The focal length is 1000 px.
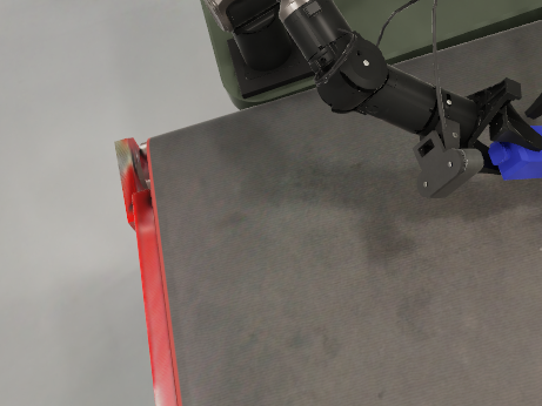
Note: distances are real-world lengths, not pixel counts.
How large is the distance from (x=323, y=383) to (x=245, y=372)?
0.327ft

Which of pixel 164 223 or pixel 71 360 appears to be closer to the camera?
pixel 164 223

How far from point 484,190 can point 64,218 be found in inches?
54.76

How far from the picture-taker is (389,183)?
1301mm

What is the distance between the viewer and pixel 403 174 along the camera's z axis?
4.272 feet

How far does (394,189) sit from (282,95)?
0.776 ft

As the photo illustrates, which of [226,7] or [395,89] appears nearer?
[395,89]

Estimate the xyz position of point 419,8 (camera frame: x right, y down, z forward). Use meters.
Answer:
(0.214, -0.283, 1.430)

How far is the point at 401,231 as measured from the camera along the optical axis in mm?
1263

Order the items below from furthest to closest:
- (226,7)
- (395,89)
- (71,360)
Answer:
1. (71,360)
2. (226,7)
3. (395,89)

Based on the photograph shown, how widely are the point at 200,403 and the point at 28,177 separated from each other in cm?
141.4

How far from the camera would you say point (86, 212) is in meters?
2.418

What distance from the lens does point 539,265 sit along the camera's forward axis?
3.914 feet

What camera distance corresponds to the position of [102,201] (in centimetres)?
242.2

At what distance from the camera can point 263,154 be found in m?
1.373

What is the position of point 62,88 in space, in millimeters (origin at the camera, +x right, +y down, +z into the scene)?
(-527, -294, 2623)

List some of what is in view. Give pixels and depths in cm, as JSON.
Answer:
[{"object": "blue bottle shaped block", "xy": [522, 164], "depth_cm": 108.1}]

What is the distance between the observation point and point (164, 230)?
1.355 m
